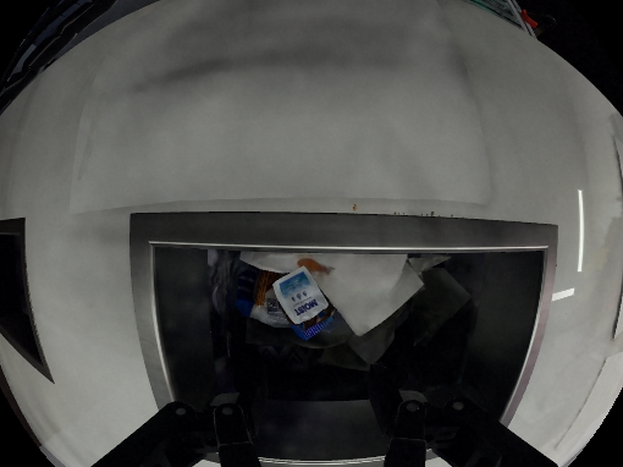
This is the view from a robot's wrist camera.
how far apart the white rectangular sheet at (365, 64) and the white sachet at (287, 290)
I need it in cm. Reply in plain English.
Answer:
I get 22.2 centimeters.
What is the depth value of the white sachet at (287, 290) in cm? Reply in plain English.
Answer:
I'd estimate 25.6 centimeters.
Tell me the distance from the viewpoint to the white rectangular sheet at (365, 64). I need it in cm. Reply in plain English.
Answer:
10.7 centimeters.
